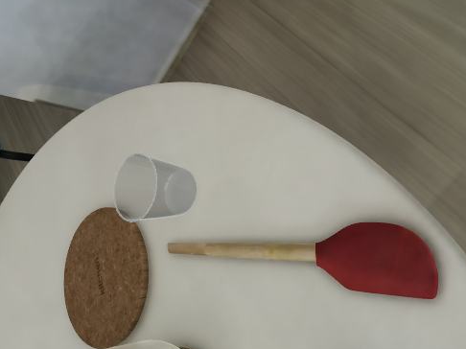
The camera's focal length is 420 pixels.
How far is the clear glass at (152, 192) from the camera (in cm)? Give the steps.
Physical span ≈ 9.3 cm
Opposite edges: (115, 180), (191, 206)
Apparent span = sqrt((191 - 115)^2 + (206 - 180)^2) = 80 px
Depth = focal length * physical span / apparent span = 420 * 9.3 / 80 = 48.8 cm
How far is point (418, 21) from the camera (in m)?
1.189
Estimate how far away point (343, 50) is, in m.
1.315
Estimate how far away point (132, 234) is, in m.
0.555
